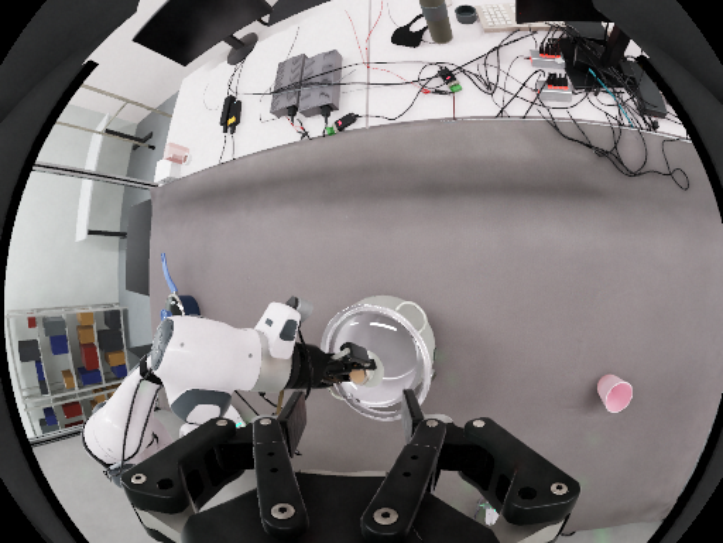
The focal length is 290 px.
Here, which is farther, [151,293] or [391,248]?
[151,293]

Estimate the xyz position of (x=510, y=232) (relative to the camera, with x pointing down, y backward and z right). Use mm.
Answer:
(-90, -596, 344)

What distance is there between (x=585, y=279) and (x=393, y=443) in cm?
66.2

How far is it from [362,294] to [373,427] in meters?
0.39

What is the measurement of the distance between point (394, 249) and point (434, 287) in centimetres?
13.6

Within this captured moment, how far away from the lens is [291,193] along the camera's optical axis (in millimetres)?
836

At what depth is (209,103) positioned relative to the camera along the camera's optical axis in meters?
1.06

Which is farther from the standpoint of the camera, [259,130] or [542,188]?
[259,130]

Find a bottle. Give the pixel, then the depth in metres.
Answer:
(438, 7), 0.494 metres

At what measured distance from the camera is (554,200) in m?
0.55

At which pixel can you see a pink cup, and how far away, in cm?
(622, 390), 43.5 cm

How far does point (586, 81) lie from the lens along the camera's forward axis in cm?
47.7

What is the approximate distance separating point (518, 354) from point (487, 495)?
24.16 inches

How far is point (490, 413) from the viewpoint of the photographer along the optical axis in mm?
608

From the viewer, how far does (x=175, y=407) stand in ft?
0.98

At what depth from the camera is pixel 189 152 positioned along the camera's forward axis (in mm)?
1107

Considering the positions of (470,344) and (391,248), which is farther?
(391,248)

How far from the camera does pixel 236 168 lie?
94.3 centimetres

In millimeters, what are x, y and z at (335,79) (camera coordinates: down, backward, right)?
(-586, -741, -80)
